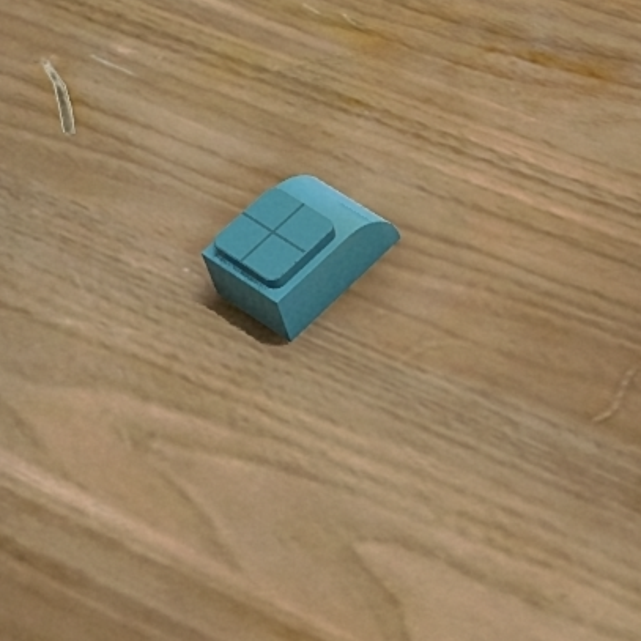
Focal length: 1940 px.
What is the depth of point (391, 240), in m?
0.578
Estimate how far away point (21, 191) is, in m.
0.611
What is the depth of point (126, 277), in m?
0.584
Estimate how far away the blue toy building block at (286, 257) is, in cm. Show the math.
Actual size ~ 4.6 cm
Edge pixels: (236, 305), (349, 198)
Size in the image = sqrt((349 - 236)**2 + (305 - 198)**2) = 156 px
Depth = focal length * actual size / size in the image = 1940 * 4.6 / 156 = 57.2 cm
